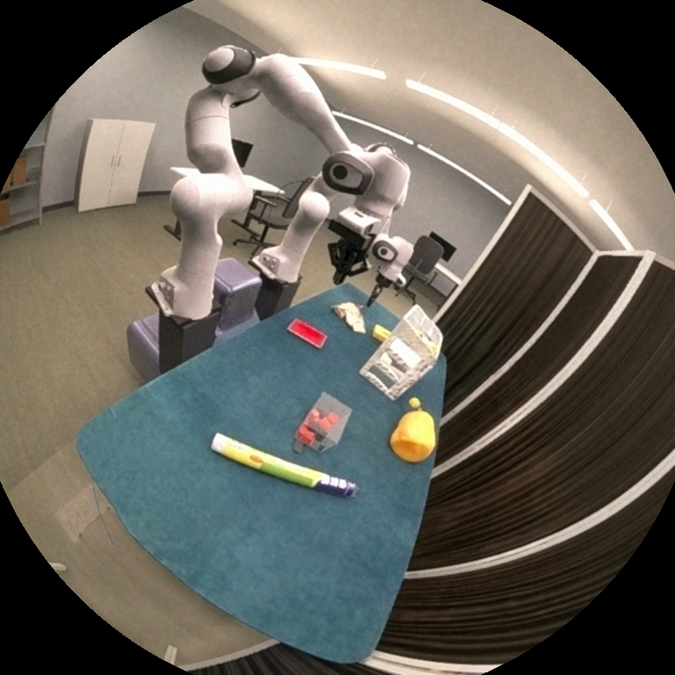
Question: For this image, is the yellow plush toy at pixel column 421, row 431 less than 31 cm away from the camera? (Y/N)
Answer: N

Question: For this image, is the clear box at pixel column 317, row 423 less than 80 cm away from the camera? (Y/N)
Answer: Y

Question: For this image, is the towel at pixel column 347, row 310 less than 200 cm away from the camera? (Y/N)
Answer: Y

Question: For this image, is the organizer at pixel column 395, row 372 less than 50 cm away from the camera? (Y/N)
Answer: N

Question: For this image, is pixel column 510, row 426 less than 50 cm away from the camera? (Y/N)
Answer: N

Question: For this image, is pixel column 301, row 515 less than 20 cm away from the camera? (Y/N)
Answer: N

